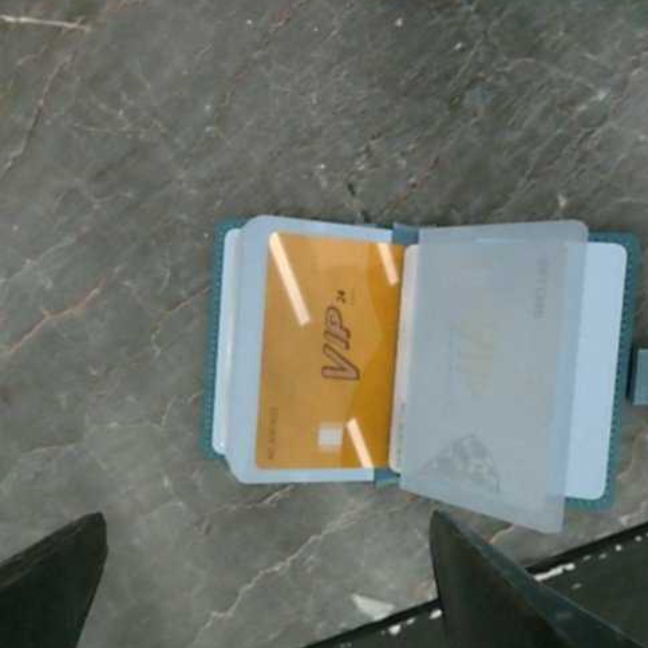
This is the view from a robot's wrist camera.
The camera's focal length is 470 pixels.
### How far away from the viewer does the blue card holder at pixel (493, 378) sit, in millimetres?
about 159 millimetres

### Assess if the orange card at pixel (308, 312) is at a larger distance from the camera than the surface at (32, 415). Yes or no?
no

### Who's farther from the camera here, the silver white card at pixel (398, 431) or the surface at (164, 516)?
the surface at (164, 516)

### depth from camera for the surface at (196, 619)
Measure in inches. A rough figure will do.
about 8 inches

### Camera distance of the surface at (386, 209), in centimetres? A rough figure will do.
about 20 centimetres

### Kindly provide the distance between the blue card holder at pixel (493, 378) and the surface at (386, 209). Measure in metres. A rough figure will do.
about 0.08 metres

